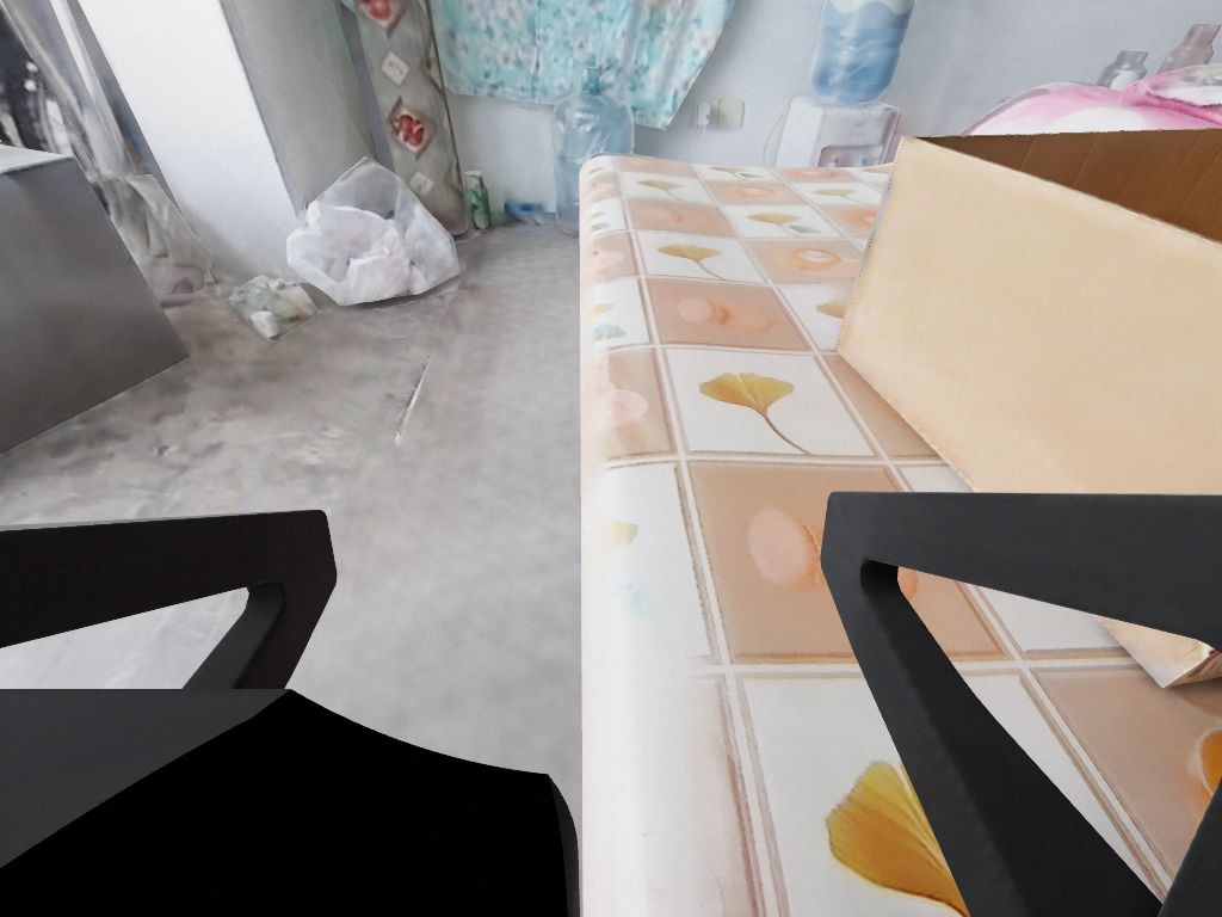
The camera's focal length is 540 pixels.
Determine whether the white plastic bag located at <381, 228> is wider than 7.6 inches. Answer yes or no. yes
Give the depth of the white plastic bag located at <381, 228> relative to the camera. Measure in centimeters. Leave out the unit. 136.7
